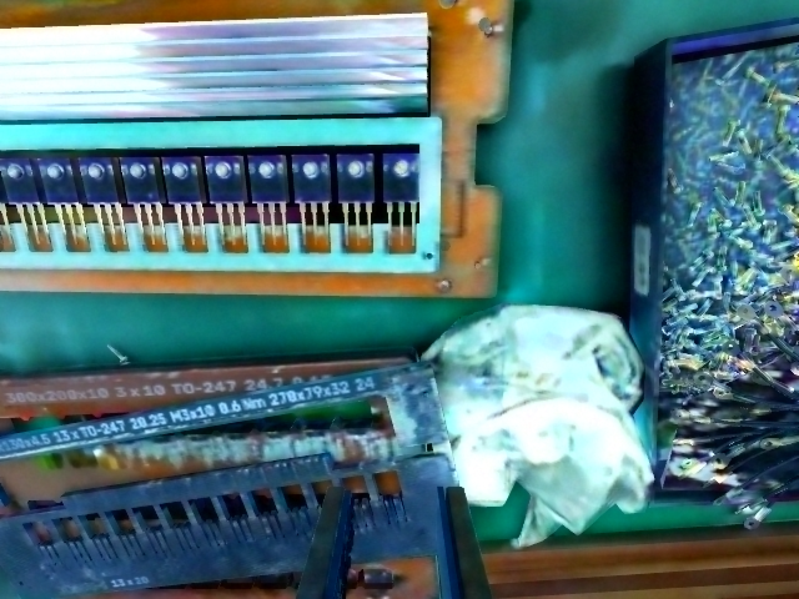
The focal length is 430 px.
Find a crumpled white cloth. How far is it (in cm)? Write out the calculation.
Location: (577, 392)
Edge pixels: (514, 303), (585, 529)
Span in the image = sqrt((585 - 514)^2 + (529 - 303)^2) = 237 px
True span: about 13.4 cm
Depth = focal length * true span / span in the image = 430 * 13.4 / 237 = 24.3 cm
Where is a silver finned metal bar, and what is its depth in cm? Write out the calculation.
Location: (327, 66)
Edge pixels: (212, 21), (215, 120)
Span in the image = sqrt((215 - 212)^2 + (120 - 21)^2) = 99 px
True span: about 4.2 cm
Depth = focal length * true span / span in the image = 430 * 4.2 / 99 = 18.2 cm
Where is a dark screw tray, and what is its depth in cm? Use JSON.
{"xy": [656, 171], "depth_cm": 18.9}
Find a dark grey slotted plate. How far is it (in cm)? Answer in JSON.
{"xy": [130, 554], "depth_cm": 29.3}
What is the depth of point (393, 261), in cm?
20.5
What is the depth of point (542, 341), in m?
0.236
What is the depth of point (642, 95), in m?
0.194
